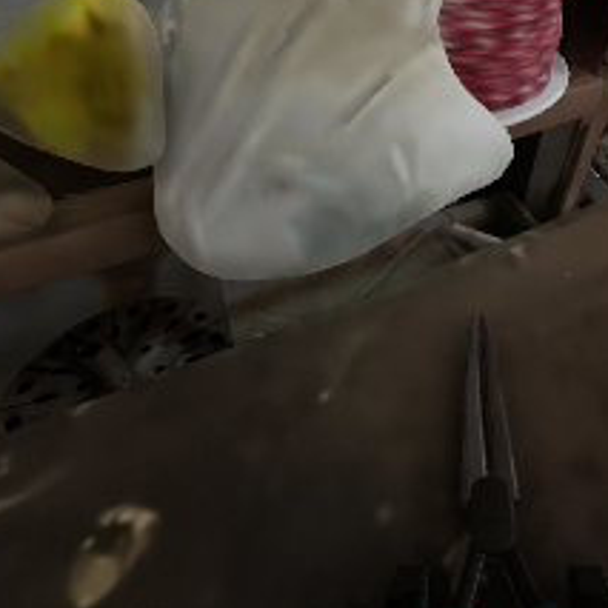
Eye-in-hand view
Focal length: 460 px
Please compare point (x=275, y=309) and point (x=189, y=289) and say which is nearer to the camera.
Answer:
Point (x=275, y=309).
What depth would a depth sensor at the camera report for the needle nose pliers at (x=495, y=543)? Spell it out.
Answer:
One hundred thirty millimetres.
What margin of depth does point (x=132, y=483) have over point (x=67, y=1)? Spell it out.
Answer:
Seventy-six millimetres.
